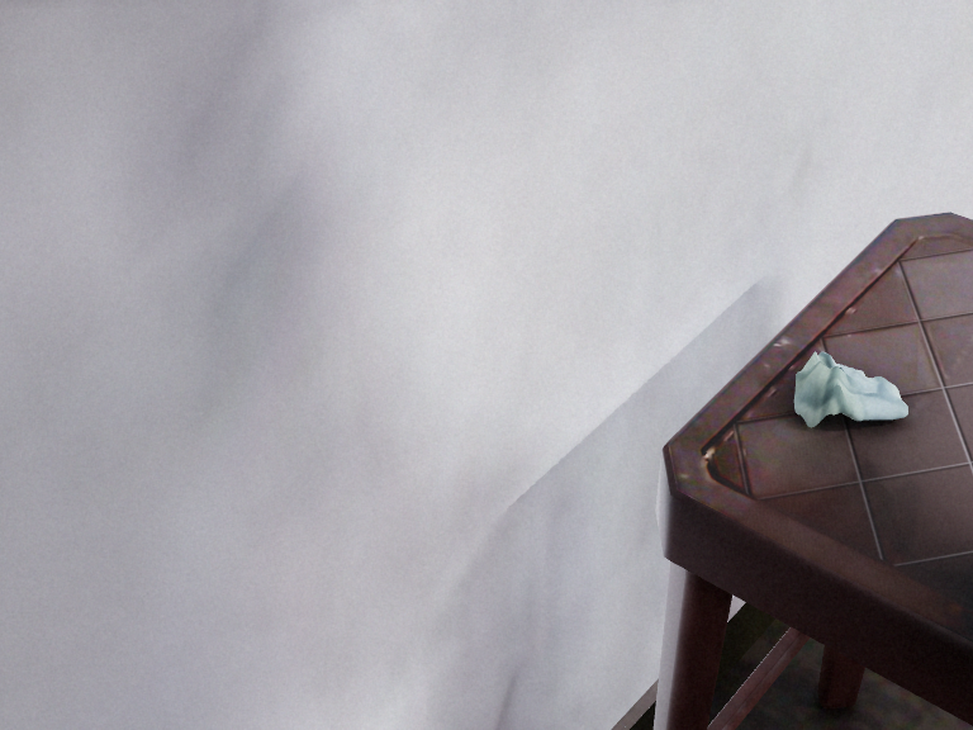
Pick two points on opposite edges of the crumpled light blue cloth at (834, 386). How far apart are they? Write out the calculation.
Real size ≈ 5.7 cm
Edges: (795, 390), (889, 382)
Apparent size = √((889 - 795)² + (390 - 382)²) = 94 px
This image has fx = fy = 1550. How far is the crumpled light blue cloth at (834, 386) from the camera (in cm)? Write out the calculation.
Distance from the camera = focal length × real size / apparent size = 1550 × 5.7 / 94 = 94.0 cm
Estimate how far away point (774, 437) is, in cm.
92.7
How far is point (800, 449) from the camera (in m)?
0.918
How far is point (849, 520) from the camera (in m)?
0.871
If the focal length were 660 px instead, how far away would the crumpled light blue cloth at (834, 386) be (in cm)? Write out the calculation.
Distance from the camera = focal length × real size / apparent size = 660 × 5.7 / 94 = 40.0 cm
